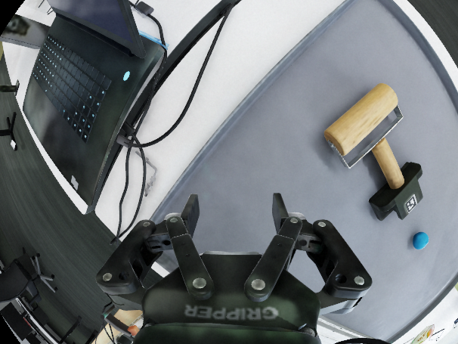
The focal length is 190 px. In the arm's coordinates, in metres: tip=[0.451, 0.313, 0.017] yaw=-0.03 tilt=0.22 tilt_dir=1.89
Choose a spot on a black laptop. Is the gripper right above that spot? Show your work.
Black laptop: at (69, 63)
Where the gripper would land: (242, 177)
Gap right in the image ≈ -0.310 m
Gap up in the image ≈ 0.215 m
Image right, in the arm's axes = (cos(yaw), sin(yaw)) = (cos(-0.03), sin(-0.03)) = (1.000, -0.030)
Image up, in the arm's axes = (-sin(yaw), cos(yaw)) = (0.030, 1.000)
Move = gap right × image right + gap up × image up = -0.310 × (1.000, -0.030) + 0.215 × (0.030, 1.000) = (-0.304, 0.224) m
Target = tip + move = (0.451, 0.313) + (-0.304, 0.224) = (0.147, 0.537) m
Distance to move = √((-0.304)² + 0.224²) = 0.378 m
Lined up (within 0.02 m)? 0.378 ≥ 0.02, so no
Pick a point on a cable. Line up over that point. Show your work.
Cable: at (229, 6)
Where the gripper would land: (242, 177)
Gap right in the image ≈ -0.020 m
Gap up in the image ≈ 0.261 m
Image right, in the arm's axes = (cos(yaw), sin(yaw)) = (cos(-0.03), sin(-0.03)) = (1.000, -0.030)
Image up, in the arm's axes = (-sin(yaw), cos(yaw)) = (0.030, 1.000)
Move = gap right × image right + gap up × image up = -0.020 × (1.000, -0.030) + 0.261 × (0.030, 1.000) = (-0.012, 0.262) m
Target = tip + move = (0.451, 0.313) + (-0.012, 0.262) = (0.439, 0.575) m
Distance to move = √((-0.012)² + 0.262²) = 0.262 m
Lined up to begin with (within 0.02 m)? 0.262 ≥ 0.02, so no
